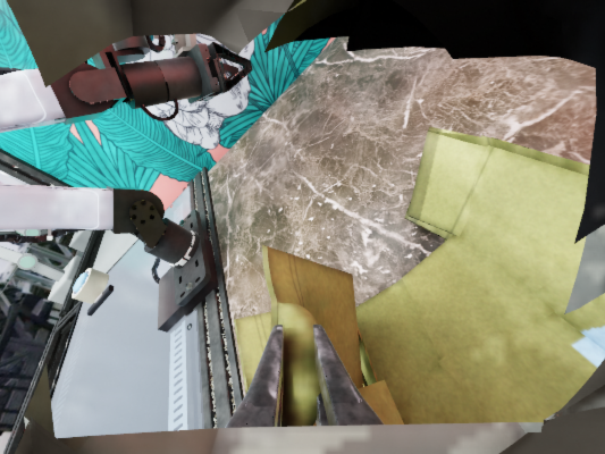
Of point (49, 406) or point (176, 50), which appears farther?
point (176, 50)

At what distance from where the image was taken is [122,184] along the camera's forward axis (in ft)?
2.238

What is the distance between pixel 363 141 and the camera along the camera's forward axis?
1.269 feet

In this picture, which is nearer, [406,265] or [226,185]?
[406,265]

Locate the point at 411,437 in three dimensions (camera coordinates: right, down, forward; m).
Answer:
(0.007, 0.014, 0.020)

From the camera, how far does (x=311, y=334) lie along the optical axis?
10.1 centimetres

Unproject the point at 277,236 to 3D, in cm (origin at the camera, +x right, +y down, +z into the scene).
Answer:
(-3.6, 1.4, 39.9)

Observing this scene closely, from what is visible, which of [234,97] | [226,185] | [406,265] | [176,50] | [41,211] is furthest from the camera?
[234,97]

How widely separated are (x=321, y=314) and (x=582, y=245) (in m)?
0.145

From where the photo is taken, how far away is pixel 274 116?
2.009ft

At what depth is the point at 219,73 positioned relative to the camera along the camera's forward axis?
0.429 m

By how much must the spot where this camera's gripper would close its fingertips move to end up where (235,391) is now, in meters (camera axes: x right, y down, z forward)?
(-0.072, 0.139, 0.201)

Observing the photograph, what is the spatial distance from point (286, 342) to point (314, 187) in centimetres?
31.3

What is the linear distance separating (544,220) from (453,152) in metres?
0.084

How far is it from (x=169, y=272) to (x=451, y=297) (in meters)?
0.453

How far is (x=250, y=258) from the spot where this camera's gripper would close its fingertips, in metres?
0.314

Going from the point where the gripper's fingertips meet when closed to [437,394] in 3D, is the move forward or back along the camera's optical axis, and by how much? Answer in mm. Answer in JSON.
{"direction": "forward", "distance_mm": 85}

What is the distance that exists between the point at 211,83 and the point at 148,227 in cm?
23.2

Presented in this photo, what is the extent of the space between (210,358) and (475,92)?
1.436ft

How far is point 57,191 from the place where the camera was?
339 millimetres

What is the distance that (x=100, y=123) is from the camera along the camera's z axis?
0.591 meters

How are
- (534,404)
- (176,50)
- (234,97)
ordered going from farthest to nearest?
(234,97), (176,50), (534,404)

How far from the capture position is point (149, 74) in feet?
1.248

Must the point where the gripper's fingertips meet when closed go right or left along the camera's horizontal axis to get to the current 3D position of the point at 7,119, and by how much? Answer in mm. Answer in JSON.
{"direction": "left", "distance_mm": 325}

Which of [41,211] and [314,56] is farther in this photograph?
[314,56]

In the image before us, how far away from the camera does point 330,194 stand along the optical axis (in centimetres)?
37.4

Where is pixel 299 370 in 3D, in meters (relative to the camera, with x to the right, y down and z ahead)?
(-0.002, 0.048, 0.096)
